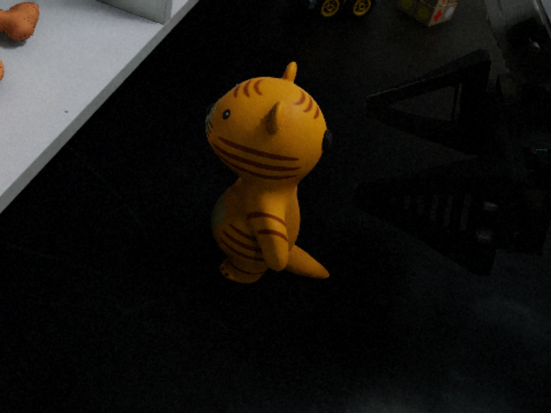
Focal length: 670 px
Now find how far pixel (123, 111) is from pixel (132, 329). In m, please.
0.213 m.
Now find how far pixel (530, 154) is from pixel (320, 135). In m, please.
0.113 m.
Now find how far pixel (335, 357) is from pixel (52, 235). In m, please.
0.199 m.
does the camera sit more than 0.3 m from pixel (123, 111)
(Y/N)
Y.
